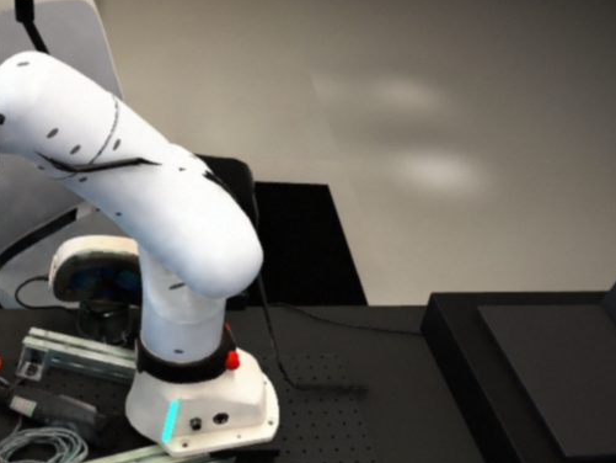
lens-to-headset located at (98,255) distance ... 127.0 cm.
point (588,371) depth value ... 133.9 cm.
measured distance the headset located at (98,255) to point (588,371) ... 80.0 cm.
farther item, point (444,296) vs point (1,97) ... Point (444,296).
